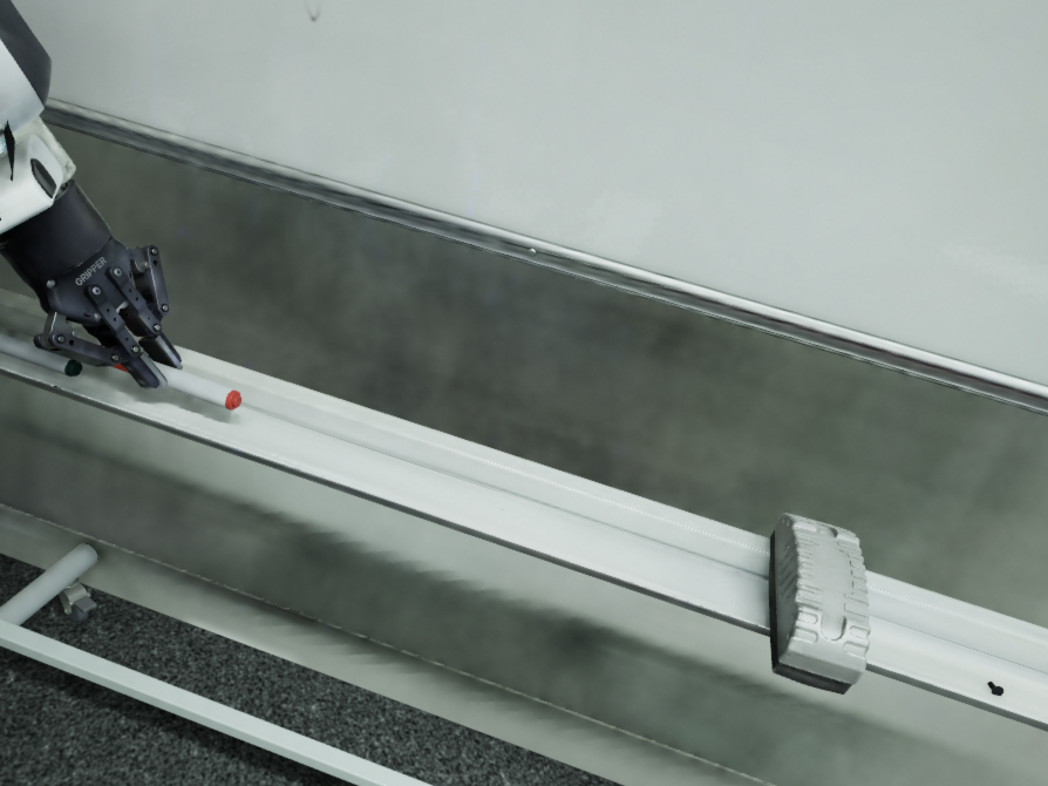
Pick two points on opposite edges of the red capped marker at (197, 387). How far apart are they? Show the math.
Real size ≈ 7.1 cm
Edges: (163, 375), (241, 403)
Size in the image = √((241 - 163)² + (403 - 375)²) = 83 px
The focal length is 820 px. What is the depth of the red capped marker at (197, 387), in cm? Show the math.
Distance from the camera = focal length · real size / size in the image = 820 · 7.1 / 83 = 70.1 cm
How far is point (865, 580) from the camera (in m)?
0.607
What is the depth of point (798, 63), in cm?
51.6
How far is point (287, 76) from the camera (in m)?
0.601
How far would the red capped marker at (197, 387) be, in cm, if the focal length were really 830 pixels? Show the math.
Distance from the camera = focal length · real size / size in the image = 830 · 7.1 / 83 = 71.0 cm
